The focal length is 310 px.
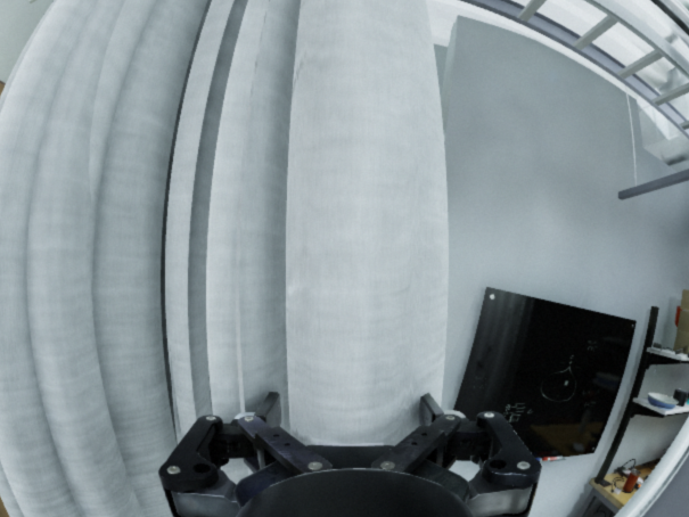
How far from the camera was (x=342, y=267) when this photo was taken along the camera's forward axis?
14.2 centimetres

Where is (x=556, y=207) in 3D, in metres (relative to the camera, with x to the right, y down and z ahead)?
(1.087, -0.261, 1.329)

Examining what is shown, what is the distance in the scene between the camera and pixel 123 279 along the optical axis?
16.9cm

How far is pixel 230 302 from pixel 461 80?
170.2 cm

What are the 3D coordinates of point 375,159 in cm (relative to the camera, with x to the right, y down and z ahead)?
(1.5, -4.7, 14.4)

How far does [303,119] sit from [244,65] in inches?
2.50

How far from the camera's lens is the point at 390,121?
5.83 inches

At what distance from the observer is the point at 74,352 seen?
11.2 cm

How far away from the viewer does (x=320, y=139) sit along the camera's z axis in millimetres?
143

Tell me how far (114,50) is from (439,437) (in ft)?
0.882

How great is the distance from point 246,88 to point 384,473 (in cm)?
19.6

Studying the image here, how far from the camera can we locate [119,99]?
0.516ft

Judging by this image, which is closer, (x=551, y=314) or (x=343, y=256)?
(x=343, y=256)

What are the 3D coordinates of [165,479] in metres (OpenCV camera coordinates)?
(-0.061, 0.076, 0.075)

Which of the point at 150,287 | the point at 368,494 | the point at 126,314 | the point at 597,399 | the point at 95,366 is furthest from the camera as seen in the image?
the point at 597,399

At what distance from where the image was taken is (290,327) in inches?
6.17

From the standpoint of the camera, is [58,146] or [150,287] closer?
[58,146]

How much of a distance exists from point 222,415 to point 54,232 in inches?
5.25

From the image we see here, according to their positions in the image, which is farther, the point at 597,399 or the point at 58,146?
the point at 597,399

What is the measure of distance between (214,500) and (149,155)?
0.697 ft

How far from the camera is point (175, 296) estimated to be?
0.538 ft

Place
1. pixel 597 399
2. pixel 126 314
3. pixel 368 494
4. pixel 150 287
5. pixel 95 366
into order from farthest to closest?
pixel 597 399
pixel 150 287
pixel 126 314
pixel 95 366
pixel 368 494

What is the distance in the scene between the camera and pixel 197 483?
80mm
